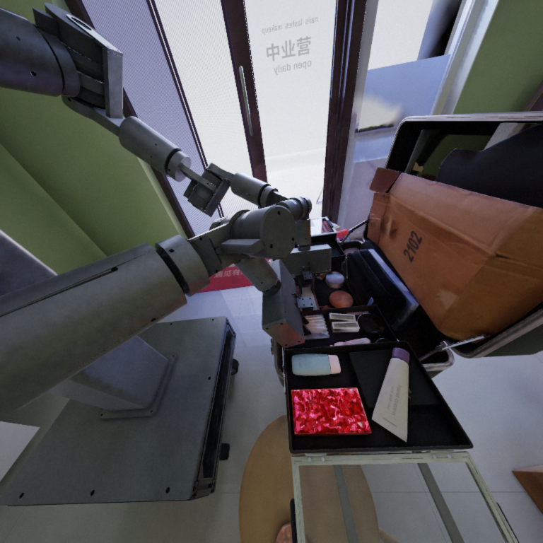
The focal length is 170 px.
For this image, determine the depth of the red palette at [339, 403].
30.1 cm

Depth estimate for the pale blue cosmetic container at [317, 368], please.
34.7 cm

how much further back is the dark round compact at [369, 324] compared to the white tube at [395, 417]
15.4 cm

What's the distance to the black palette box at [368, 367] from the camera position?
34.1 cm

